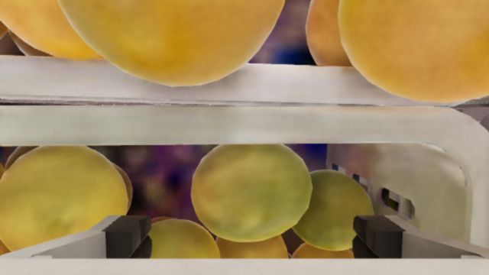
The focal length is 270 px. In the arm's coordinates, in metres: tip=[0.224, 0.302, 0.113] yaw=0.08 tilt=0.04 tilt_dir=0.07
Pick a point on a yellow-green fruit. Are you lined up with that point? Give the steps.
Yellow-green fruit: pixel (227, 196)
Spot straight below the gripper: (248, 212)
Offset right in the image ≈ -0.009 m
Offset up in the image ≈ 0.007 m
Image right, in the arm's axes = (cos(yaw), sin(yaw)) = (cos(0.08), sin(0.08)) = (0.997, 0.080)
Image up, in the arm's axes = (-sin(yaw), cos(yaw)) = (-0.080, 0.997)
Move = offset right × image right + offset up × image up = -0.009 × (0.997, 0.080) + 0.007 × (-0.080, 0.997) = (-0.010, 0.006) m
Goal = tip + move = (0.224, 0.302) + (-0.010, 0.006) = (0.214, 0.308) m
Distance to move = √((-0.010)² + 0.006²) = 0.012 m
Lined up (within 0.02 m)? 0.012 < 0.02, so yes
